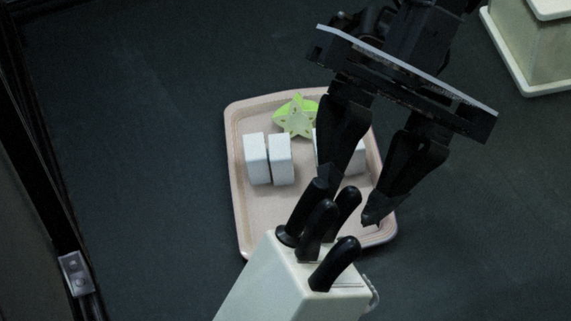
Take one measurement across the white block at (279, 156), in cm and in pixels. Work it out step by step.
Real size ≈ 5.1 cm
Edges: (277, 133), (283, 185)
Size in pixels = √((283 - 277)² + (185 - 133)²) = 52 px
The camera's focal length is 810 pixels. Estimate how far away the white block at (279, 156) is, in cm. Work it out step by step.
Depth = focal length × real size / size in pixels = 810 × 5.1 / 52 = 79.4 cm
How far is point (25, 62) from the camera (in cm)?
93.6
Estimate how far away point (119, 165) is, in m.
0.84
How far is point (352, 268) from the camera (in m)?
0.61
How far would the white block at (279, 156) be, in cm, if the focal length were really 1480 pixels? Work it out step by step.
Depth = focal length × real size / size in pixels = 1480 × 5.1 / 52 = 145.2 cm
